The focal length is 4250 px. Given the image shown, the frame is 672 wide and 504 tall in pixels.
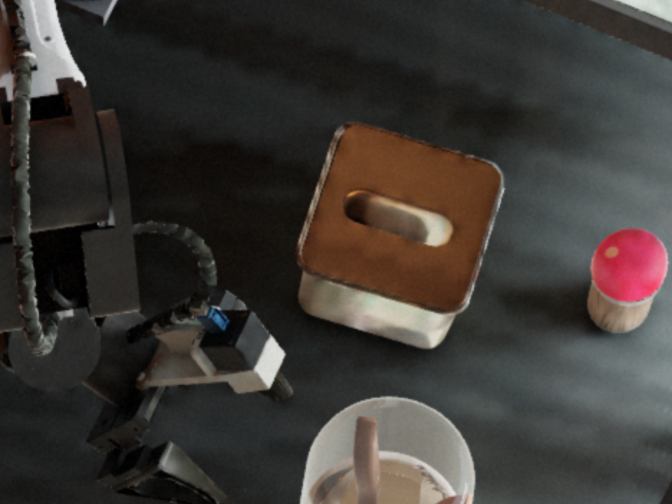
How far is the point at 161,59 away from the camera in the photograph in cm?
298.8

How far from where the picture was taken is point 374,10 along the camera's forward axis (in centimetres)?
301.0

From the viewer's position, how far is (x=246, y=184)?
2.952m

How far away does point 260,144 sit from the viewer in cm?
296.5

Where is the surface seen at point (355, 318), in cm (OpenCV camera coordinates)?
(1.3, 4.5, 289.1)

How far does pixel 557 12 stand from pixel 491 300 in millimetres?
294

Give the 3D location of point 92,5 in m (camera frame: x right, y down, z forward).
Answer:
(-0.152, -0.154, 2.648)

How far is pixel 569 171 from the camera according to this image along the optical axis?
9.730 ft

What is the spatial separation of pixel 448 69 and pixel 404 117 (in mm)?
49

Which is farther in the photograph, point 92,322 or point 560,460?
point 560,460

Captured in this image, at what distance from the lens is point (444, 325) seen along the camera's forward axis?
112.91 inches

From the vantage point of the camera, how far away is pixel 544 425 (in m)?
2.889

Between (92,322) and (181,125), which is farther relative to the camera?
(181,125)

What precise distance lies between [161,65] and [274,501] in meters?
0.335

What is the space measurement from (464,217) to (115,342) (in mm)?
305

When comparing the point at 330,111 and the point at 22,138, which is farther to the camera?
the point at 330,111

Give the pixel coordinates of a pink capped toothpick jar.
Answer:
(598, 303)

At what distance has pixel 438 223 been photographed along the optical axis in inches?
112.74

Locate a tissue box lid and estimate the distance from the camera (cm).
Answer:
[451, 190], 286.6 cm
